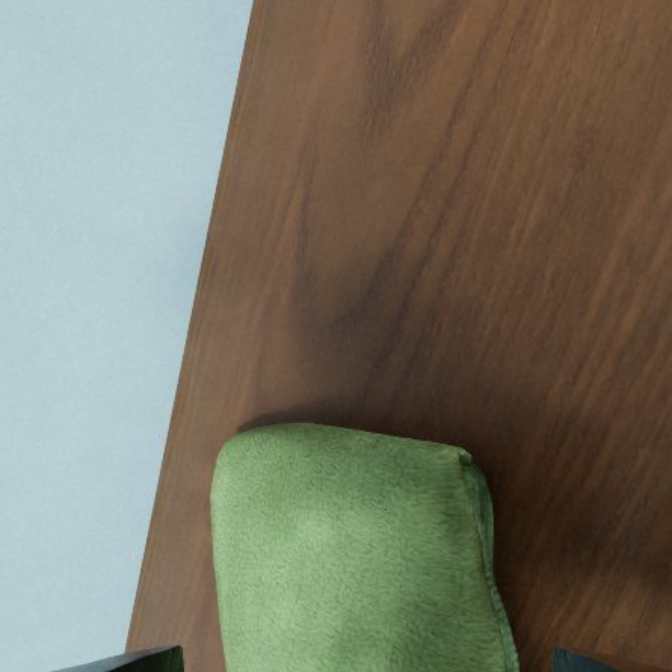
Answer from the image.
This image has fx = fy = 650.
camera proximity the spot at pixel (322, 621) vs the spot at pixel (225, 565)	the spot at pixel (322, 621)
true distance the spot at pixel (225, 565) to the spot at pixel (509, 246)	186 mm
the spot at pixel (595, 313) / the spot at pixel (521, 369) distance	32 mm
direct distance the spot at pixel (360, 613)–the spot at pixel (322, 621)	20 mm
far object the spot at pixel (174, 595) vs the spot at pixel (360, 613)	the spot at pixel (174, 595)
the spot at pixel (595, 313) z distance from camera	201 mm
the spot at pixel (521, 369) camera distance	220 mm
